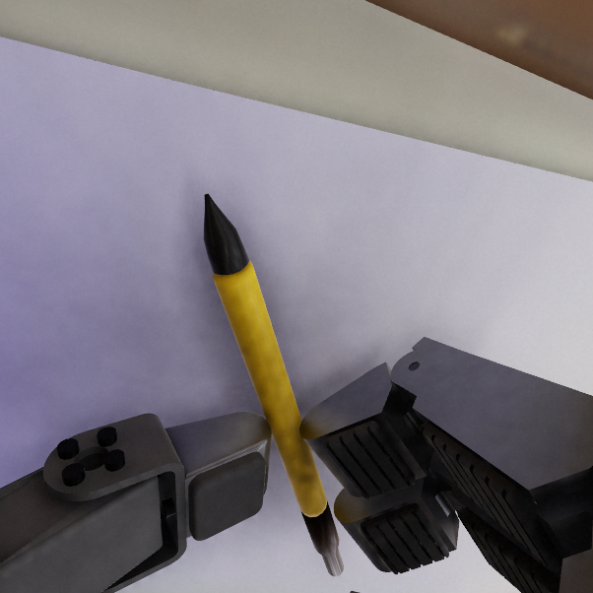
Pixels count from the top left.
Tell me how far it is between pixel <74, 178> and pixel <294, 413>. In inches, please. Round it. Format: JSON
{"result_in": 3}

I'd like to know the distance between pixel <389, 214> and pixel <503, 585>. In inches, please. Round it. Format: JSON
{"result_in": 8}

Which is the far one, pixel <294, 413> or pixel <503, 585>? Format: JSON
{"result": "pixel <503, 585>"}

